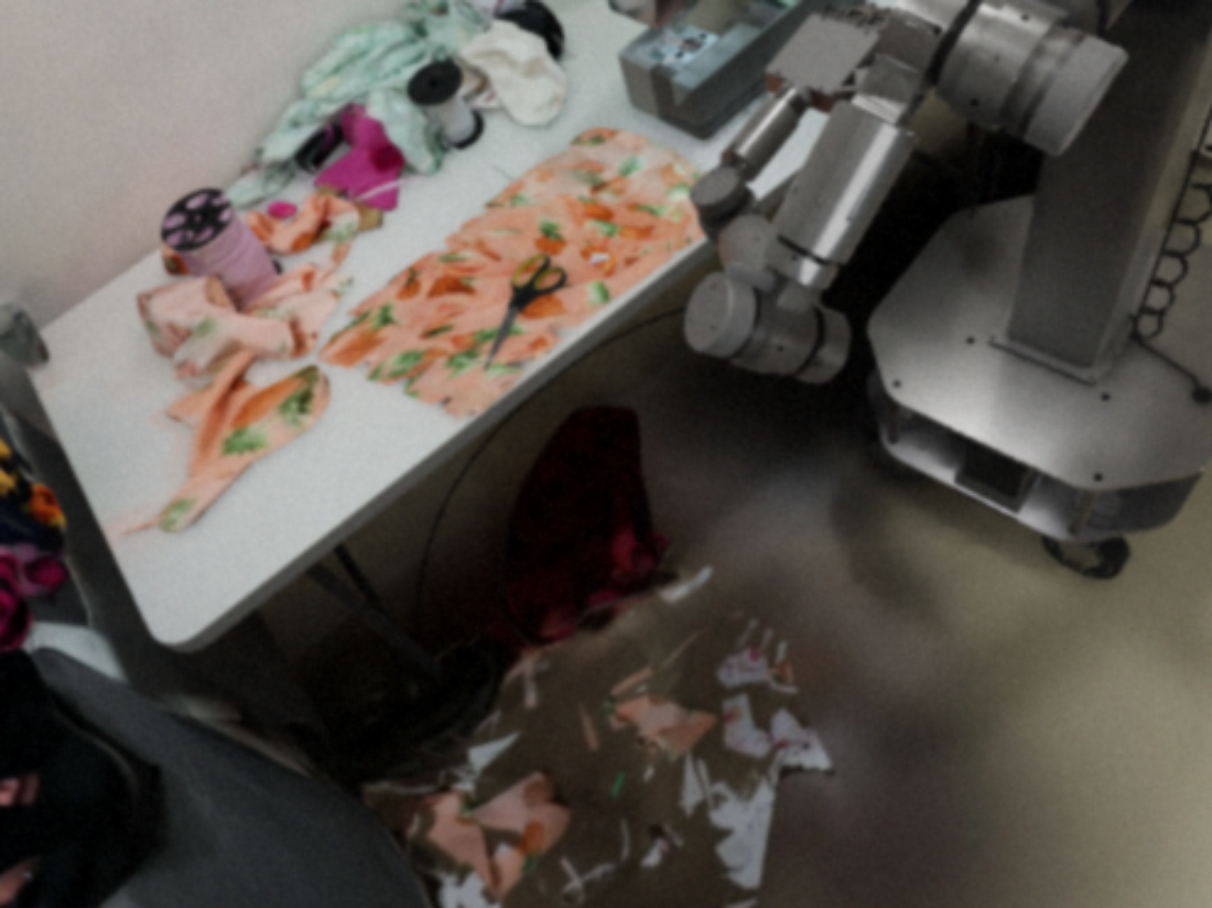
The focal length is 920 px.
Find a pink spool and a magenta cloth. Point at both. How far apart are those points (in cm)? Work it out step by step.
Pink spool: at (204, 227), depth ≈ 134.9 cm
Magenta cloth: at (381, 153), depth ≈ 150.8 cm
Difference across the image ≈ 27.4 cm
Depth difference = 150.8 − 134.9 = 15.9 cm
Total distance = √(difference across the image² + depth difference²) = √(27.4² + 15.9²) = 31.7 cm
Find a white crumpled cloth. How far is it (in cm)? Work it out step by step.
Position in the image: (501, 69)
Edges: (476, 110), (546, 50)
Size in pixels = √((546 − 476)² + (110 − 50)²) = 92 px
Physical size ≈ 15.2 cm
Distance from the camera = focal length × physical size / size in pixels = 920 × 15.2 / 92 = 152.0 cm
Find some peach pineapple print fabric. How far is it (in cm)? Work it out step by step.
Position in the image: (646, 204)
Edges: (385, 385), (676, 154)
Size in pixels = √((676 − 385)² + (385 − 154)²) = 372 px
Physical size ≈ 54.9 cm
Distance from the camera = focal length × physical size / size in pixels = 920 × 54.9 / 372 = 135.8 cm
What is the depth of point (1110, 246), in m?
1.230
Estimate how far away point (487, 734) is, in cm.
181.3
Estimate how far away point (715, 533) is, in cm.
191.3
